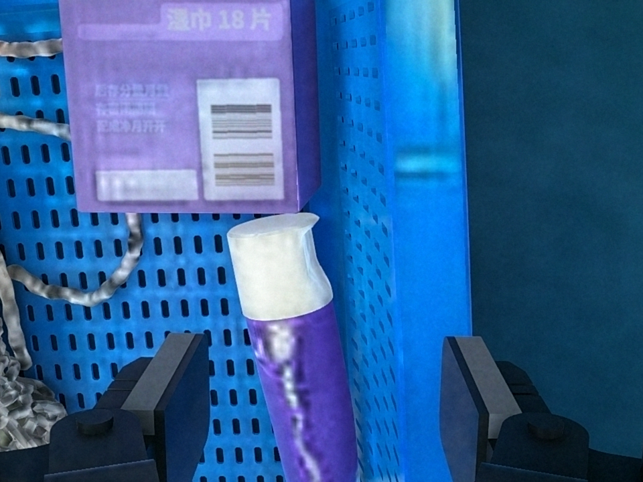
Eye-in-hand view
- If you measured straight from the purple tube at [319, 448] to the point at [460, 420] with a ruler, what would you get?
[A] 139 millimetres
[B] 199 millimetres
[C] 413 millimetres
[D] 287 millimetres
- [A]
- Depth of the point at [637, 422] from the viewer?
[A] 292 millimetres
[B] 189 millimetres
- [A]
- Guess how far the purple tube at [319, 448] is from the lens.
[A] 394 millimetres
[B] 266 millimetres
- [B]
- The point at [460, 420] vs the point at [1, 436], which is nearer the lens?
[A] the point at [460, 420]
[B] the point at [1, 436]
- [A]
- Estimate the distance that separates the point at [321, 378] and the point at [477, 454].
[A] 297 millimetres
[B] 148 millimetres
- [B]
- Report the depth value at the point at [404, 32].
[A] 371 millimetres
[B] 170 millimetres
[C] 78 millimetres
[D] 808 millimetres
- [B]
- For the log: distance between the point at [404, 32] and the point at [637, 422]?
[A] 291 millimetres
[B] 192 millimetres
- [B]
